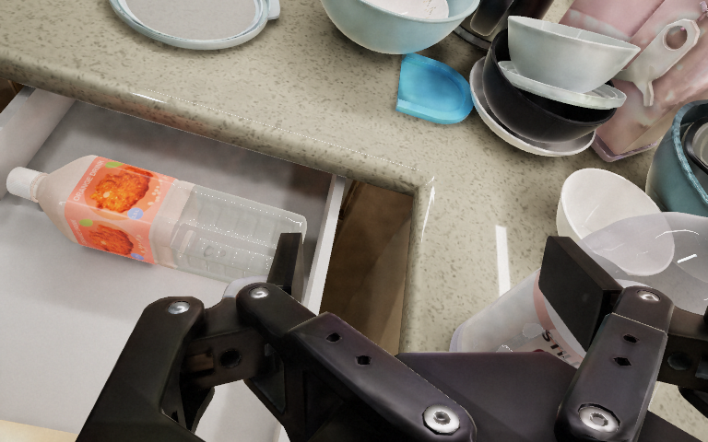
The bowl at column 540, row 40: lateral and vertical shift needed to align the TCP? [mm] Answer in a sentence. Shift 184 mm right and 70 mm up.
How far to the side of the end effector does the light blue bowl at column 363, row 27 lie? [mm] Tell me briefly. Something like 5 mm left.
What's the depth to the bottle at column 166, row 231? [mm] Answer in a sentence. The depth is 438 mm.
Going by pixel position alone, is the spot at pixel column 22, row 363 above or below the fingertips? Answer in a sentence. The spot at pixel column 22, row 363 appears below the fingertips in the 2D image.
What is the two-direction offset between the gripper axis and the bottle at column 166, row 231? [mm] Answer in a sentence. You'd move 204 mm left and 104 mm down.
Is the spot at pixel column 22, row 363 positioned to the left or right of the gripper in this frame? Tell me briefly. Left, that's it.
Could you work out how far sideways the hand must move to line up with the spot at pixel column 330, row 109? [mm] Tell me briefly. 44 mm left, approximately.
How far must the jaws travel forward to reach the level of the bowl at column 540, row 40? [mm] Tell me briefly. 361 mm ahead.
